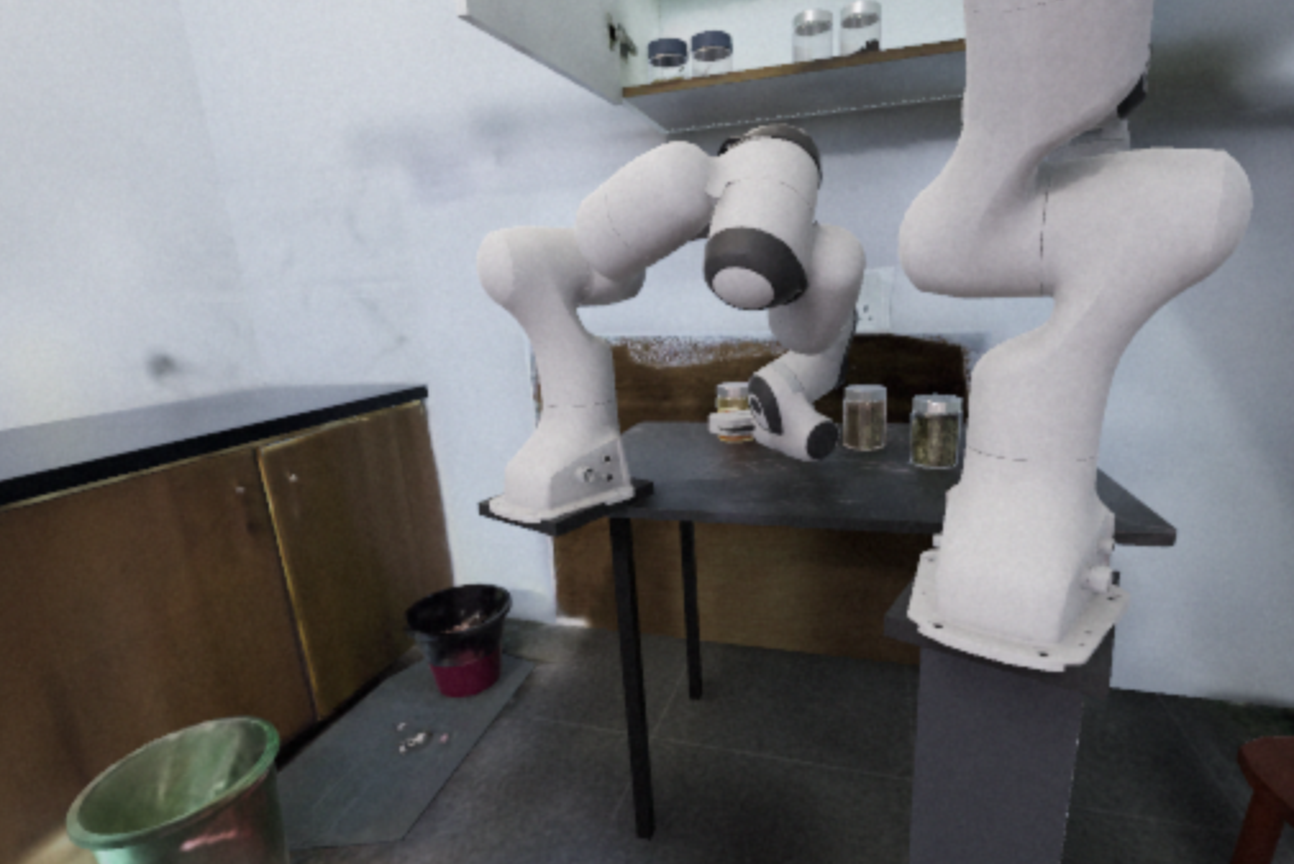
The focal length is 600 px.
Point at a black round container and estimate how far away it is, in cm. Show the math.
Pixel: (462, 624)
Endpoints: (402, 625), (504, 625)
Span in the image = 504 - 402 = 102 px
Actual span ≈ 26.5 cm
Depth = focal length · actual span / span in the image = 600 · 26.5 / 102 = 155.9 cm
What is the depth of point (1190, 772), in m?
1.274
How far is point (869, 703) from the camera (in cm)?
152.9
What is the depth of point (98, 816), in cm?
94.3
